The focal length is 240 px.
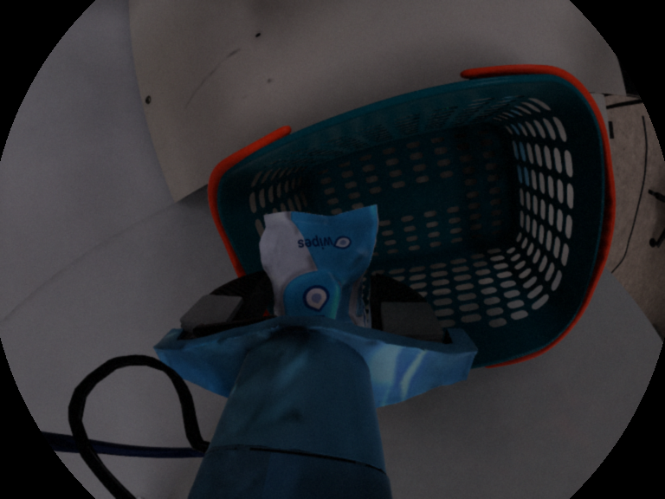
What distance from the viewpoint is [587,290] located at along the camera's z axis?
0.133 m

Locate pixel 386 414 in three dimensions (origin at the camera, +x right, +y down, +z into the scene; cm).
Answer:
(6.6, 20.2, 23.7)

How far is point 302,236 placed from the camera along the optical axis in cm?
16.9

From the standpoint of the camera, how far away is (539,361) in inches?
7.88

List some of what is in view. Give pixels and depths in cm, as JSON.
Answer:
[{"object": "teal basket", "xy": [589, 224], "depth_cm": 12.3}]

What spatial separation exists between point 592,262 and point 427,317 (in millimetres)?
191

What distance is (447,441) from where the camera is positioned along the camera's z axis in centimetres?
17.6

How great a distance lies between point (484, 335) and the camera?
0.217 m

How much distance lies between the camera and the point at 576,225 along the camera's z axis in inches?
5.68

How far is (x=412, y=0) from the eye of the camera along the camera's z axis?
0.112m

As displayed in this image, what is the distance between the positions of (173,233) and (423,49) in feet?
1.227

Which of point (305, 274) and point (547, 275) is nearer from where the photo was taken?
point (305, 274)

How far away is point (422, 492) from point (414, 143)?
0.429 metres

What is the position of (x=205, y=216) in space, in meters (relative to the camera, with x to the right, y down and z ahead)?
(-0.212, -0.056, 0.354)

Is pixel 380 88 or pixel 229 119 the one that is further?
pixel 229 119

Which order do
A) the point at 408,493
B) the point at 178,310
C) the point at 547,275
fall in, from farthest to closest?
the point at 547,275 > the point at 178,310 > the point at 408,493

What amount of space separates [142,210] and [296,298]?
26.4 cm

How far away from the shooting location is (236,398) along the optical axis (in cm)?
5.8
